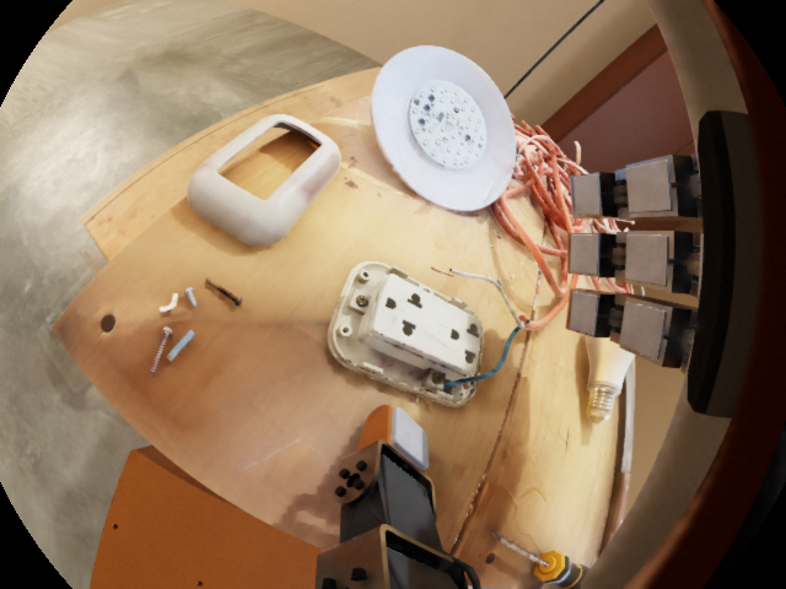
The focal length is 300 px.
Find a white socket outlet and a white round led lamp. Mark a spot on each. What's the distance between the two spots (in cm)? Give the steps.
White socket outlet: pixel (386, 309), depth ~ 14.4 cm
White round led lamp: pixel (445, 129), depth ~ 22.2 cm
Gap in the image plane ~ 15.3 cm
Depth gap = 22.2 - 14.4 = 7.8 cm
Straight-line distance = sqrt(gap in the image plane**2 + depth gap**2) = sqrt(15.3**2 + 7.8**2) = 17.2 cm
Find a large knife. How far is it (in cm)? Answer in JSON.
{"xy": [620, 476], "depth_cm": 20.5}
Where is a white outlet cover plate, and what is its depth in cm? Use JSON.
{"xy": [231, 215], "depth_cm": 13.1}
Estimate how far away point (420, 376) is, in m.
0.158
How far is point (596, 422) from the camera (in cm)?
20.7
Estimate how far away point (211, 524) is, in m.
0.331
